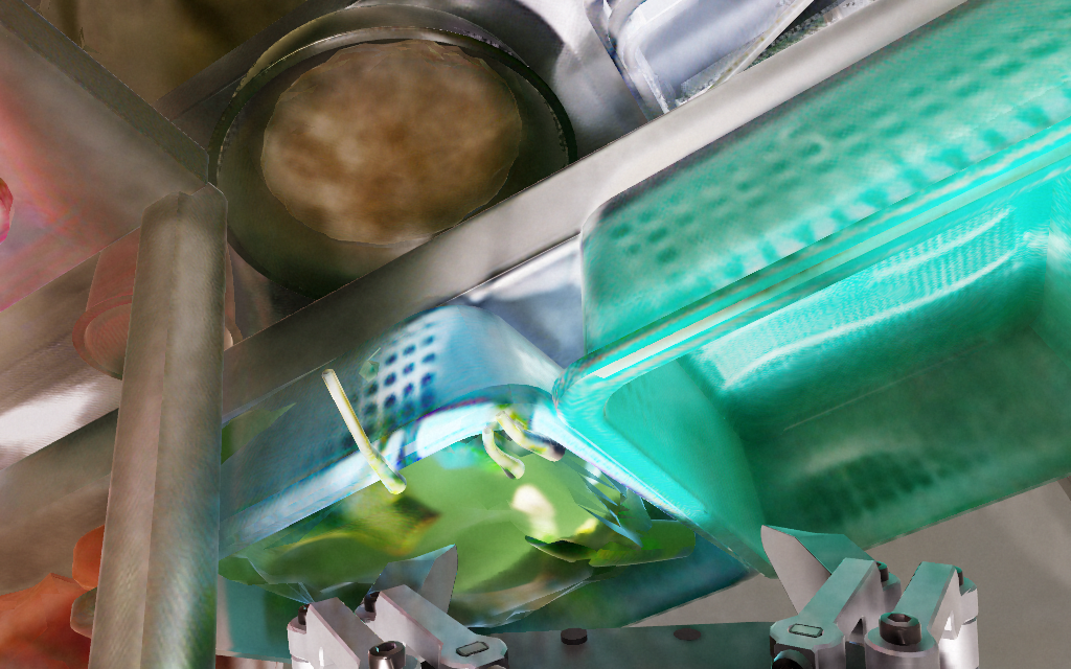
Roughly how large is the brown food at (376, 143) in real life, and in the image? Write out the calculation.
Physical size ≈ 20.6 cm
Edge pixels: (261, 153), (520, 131)
Apparent size = √((520 − 261)² + (153 − 131)²) = 260 px
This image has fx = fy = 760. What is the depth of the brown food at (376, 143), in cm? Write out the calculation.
Depth = focal length × physical size / apparent size = 760 × 20.6 / 260 = 60.2 cm
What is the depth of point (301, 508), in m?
0.299
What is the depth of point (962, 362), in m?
0.518
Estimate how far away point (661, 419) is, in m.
0.363
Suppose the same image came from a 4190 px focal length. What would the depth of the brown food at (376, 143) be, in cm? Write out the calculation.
Depth = focal length × physical size / apparent size = 4190 × 20.6 / 260 = 332.0 cm
